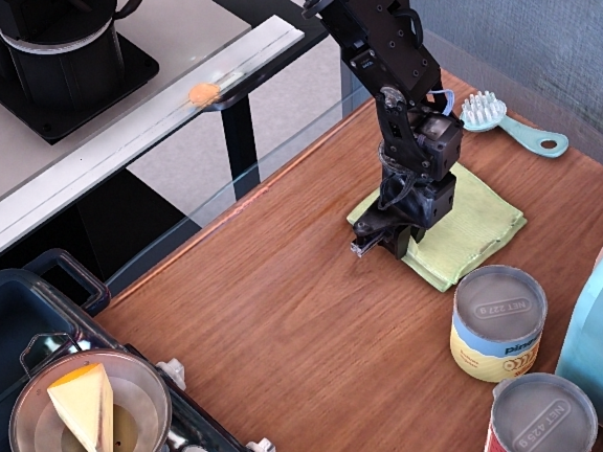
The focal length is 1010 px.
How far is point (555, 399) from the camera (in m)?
0.64
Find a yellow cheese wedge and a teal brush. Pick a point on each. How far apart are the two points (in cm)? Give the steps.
Yellow cheese wedge: at (75, 392), depth ≈ 62.0 cm
Teal brush: at (483, 119), depth ≈ 86.5 cm
Gap in the image plane ≈ 33.8 cm
Depth gap = 86.5 - 62.0 = 24.5 cm
Distance = sqrt(gap in the image plane^2 + depth gap^2) = sqrt(33.8^2 + 24.5^2) = 41.7 cm
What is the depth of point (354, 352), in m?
0.74
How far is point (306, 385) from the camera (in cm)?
72.8
